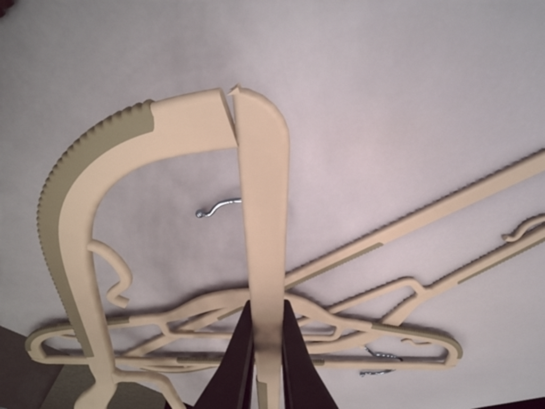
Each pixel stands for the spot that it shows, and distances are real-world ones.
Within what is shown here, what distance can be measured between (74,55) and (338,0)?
0.107 metres

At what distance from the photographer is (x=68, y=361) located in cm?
26.2

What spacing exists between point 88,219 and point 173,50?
0.256 ft

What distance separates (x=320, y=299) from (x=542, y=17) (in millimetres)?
200

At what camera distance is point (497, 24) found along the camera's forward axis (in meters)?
0.105

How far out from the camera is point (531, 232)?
0.171 meters

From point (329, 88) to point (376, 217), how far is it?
0.085 meters

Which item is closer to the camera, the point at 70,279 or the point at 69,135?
the point at 70,279

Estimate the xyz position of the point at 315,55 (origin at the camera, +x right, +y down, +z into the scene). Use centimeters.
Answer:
(1.8, -6.2, 11.1)

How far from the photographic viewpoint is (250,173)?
0.202 feet

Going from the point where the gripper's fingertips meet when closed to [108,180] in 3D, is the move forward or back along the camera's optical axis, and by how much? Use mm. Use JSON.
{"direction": "back", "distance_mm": 56}

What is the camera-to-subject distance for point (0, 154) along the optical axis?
0.137 meters

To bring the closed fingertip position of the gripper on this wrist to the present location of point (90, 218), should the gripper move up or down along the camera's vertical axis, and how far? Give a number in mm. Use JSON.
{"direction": "up", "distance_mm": 42}

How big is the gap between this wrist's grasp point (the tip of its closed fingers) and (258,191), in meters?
0.073

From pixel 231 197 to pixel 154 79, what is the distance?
0.069 metres

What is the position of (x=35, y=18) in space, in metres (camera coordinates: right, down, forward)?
(-0.091, -0.071, 0.103)

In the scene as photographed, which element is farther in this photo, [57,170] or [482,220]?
[482,220]

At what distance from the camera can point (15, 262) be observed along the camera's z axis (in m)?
0.188

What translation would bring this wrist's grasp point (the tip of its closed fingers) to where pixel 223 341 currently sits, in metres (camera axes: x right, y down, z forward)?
(-0.046, 0.088, 0.143)

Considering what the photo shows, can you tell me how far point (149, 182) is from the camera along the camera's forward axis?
14.9 centimetres

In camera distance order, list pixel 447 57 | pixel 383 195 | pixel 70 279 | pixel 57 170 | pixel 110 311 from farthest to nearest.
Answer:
pixel 110 311, pixel 383 195, pixel 447 57, pixel 70 279, pixel 57 170

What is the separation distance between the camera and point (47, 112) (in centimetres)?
12.5

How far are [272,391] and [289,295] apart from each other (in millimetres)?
69

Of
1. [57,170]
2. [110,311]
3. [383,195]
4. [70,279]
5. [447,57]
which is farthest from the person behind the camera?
[110,311]

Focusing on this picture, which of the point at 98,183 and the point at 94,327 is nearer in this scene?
the point at 98,183

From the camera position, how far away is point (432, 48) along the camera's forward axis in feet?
0.361

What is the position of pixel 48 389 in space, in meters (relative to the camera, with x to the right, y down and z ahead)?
(-0.353, 0.291, 0.423)
